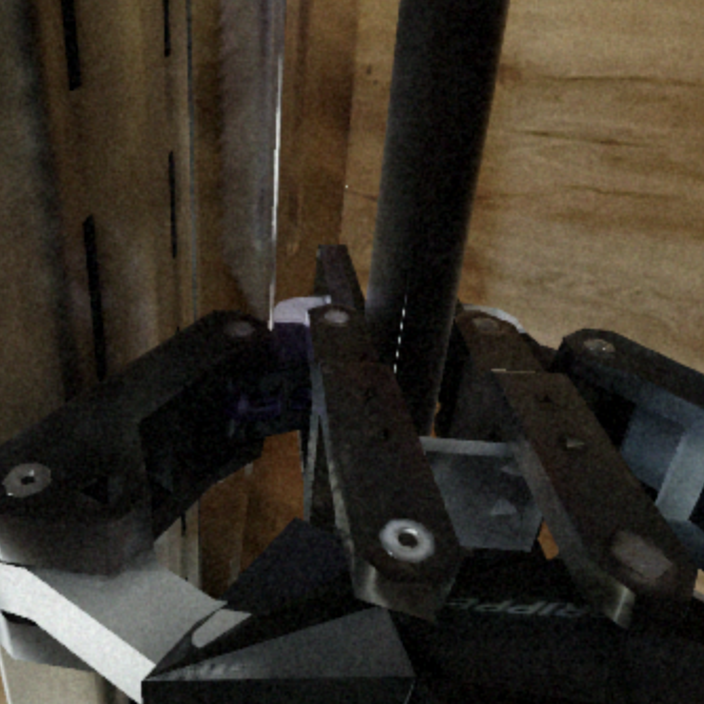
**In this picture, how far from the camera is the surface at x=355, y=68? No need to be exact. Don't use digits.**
eighty-four centimetres

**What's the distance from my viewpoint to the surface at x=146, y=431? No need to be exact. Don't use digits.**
nine centimetres

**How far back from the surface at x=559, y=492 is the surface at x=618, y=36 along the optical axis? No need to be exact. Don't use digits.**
sixty-six centimetres

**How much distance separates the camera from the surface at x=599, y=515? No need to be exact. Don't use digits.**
eight centimetres

